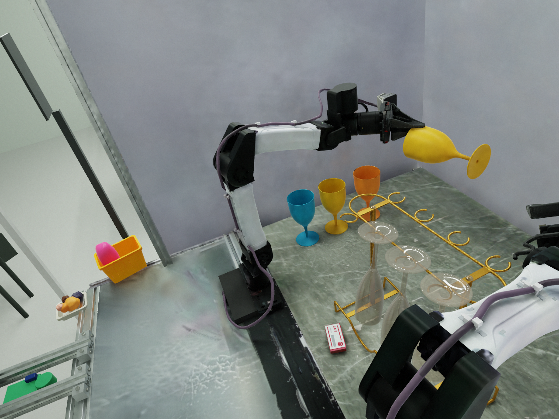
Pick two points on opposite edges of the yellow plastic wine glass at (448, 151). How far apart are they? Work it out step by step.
Real size ≈ 18.2 cm
Edges: (405, 137), (487, 164)
Size in pixels = √((487 - 405)² + (164 - 137)²) = 86 px
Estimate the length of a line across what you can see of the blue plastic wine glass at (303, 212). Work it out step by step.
Real size ≈ 18.3 cm
Edges: (298, 189), (311, 245)
Size in pixels = √((311 - 298)² + (245 - 189)²) = 57 px
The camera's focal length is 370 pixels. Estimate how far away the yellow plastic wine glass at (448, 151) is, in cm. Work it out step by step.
Distance = focal length × real size / size in pixels = 370 × 18.2 / 86 = 78.3 cm
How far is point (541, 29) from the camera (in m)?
0.84
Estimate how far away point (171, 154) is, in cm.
108.6
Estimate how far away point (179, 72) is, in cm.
97.4
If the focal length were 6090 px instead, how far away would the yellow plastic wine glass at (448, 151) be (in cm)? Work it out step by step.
Distance = focal length × real size / size in pixels = 6090 × 18.2 / 86 = 1288.8 cm
